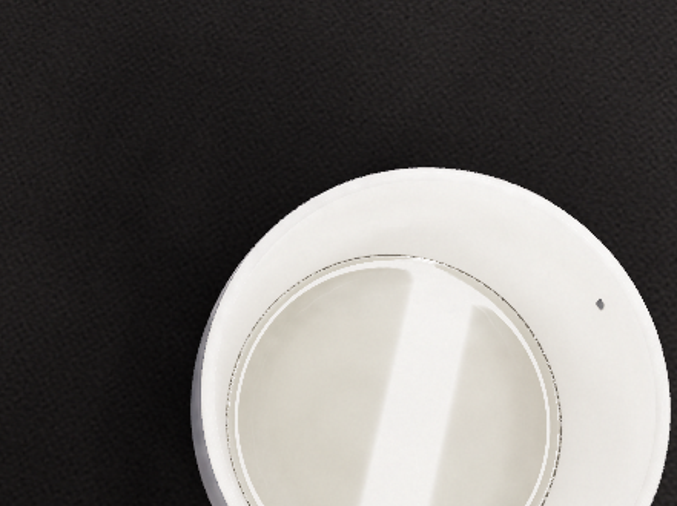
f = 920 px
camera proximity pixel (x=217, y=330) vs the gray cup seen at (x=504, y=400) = pixel (x=217, y=330)
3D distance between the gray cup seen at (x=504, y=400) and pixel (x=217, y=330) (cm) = 9.8
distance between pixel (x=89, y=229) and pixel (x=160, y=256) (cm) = 2.1
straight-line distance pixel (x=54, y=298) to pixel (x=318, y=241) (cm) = 8.0
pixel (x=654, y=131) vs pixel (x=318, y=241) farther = pixel (x=654, y=131)
